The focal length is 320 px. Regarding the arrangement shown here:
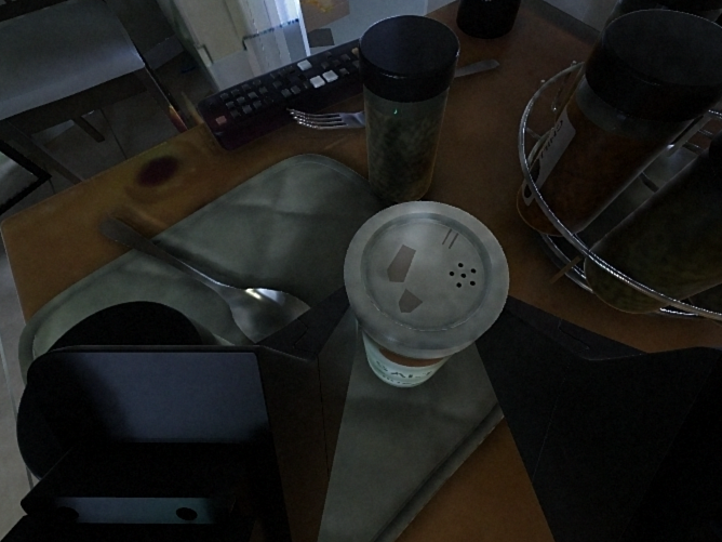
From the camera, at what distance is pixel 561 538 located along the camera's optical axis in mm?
64

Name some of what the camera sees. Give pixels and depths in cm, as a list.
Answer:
- dark lidded jar [393,136]: 16.3 cm
- black remote control [324,69]: 24.3 cm
- white salt shaker [400,272]: 8.1 cm

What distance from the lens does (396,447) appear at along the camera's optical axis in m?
0.150

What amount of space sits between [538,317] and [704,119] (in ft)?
0.664

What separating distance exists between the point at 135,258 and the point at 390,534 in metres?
0.204

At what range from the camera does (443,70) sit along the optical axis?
0.440 ft

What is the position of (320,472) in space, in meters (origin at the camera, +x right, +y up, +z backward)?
(-0.008, -0.042, -0.068)

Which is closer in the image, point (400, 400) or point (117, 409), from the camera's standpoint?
point (117, 409)

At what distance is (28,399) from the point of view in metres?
0.082

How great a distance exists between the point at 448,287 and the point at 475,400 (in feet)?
0.341

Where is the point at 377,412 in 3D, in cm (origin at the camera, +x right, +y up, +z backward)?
(0.9, -7.0, -15.8)

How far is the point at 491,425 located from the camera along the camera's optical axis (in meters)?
0.151

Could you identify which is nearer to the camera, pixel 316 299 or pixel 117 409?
pixel 117 409

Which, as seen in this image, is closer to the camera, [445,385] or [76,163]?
[445,385]

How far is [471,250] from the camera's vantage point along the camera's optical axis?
0.082m

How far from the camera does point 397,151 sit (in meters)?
0.171

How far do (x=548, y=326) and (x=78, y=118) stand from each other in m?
1.927

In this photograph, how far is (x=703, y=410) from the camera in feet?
0.125
